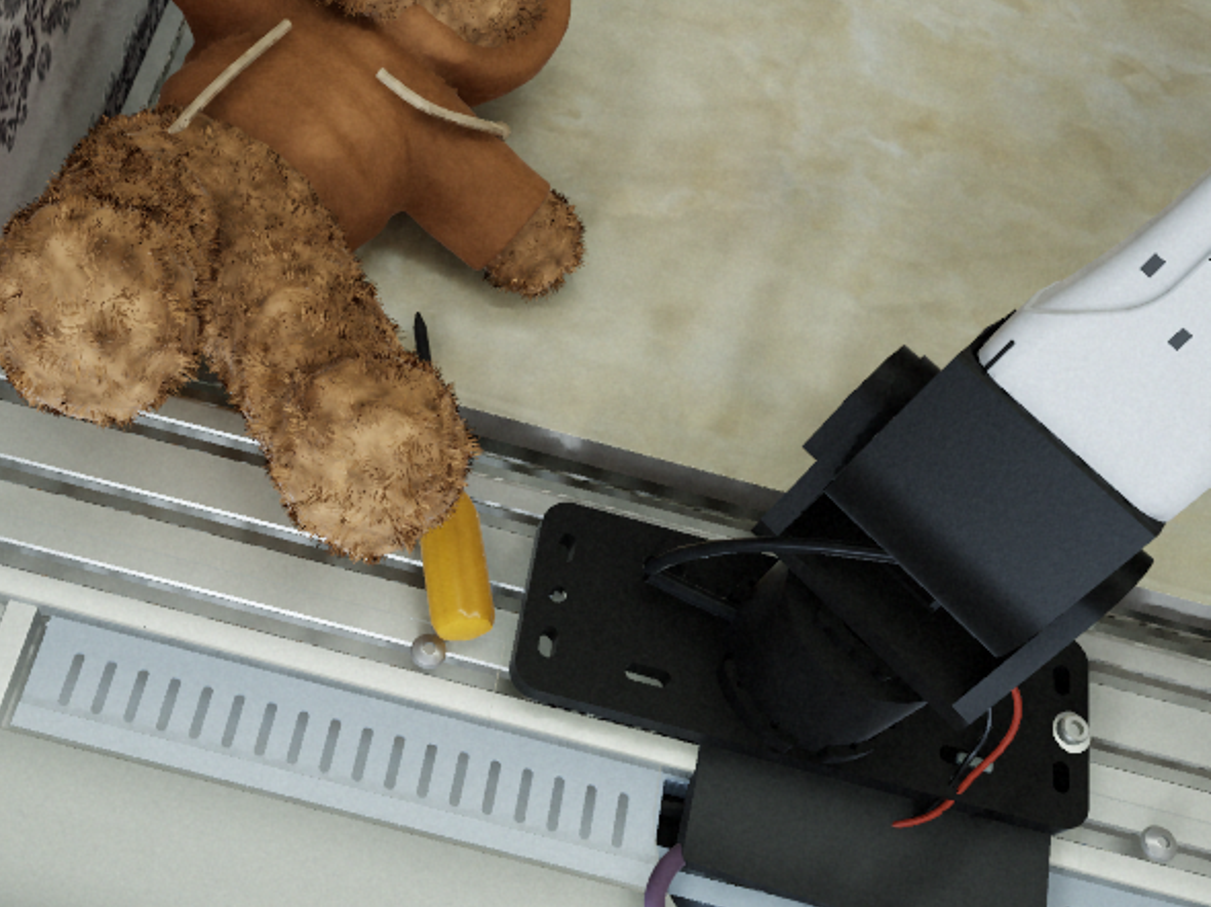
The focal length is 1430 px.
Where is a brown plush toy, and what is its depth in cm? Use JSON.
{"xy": [208, 249], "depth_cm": 45.3}
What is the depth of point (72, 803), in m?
0.455
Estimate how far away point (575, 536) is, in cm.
49.7
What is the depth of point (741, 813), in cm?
47.4
